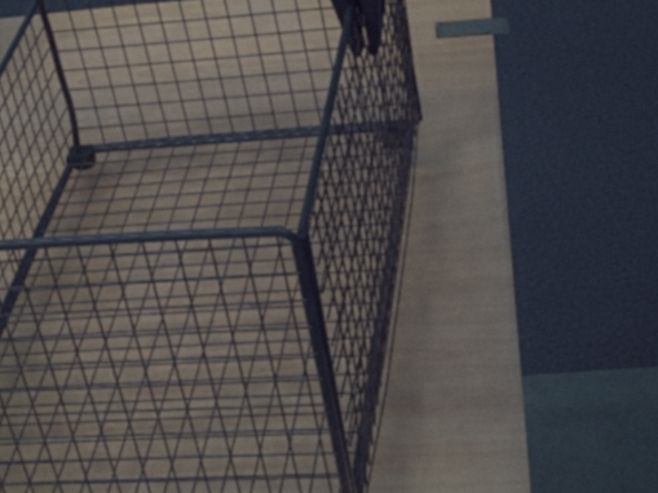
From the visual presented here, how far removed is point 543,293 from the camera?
181.1 centimetres

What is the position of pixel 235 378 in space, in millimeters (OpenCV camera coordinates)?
(-43, 61, 802)

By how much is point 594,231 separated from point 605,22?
0.458 m

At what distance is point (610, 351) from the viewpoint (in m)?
1.724

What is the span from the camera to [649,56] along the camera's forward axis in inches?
85.33

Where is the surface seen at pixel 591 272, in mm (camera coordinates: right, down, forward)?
(272, 27, 1830)

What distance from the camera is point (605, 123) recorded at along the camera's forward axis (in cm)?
205.7

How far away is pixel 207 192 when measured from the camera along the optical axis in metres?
0.932

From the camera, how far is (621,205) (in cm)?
192.0

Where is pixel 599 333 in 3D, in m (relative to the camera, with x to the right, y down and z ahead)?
(0.268, 0.086, 1.749)

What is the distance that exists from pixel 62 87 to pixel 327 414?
1.220ft

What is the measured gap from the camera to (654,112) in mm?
2062

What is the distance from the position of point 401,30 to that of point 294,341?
17.3 cm

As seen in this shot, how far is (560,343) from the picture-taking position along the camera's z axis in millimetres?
1743

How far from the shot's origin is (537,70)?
2175mm
